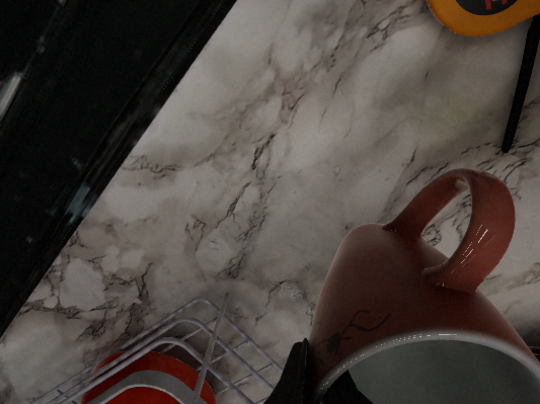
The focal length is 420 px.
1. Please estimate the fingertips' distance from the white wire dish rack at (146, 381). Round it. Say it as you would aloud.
Eleven centimetres.
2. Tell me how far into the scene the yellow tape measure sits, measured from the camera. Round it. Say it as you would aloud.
Twenty-two centimetres.
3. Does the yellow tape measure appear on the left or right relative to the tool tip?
Right.
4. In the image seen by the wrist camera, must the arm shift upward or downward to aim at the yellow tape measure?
Up.
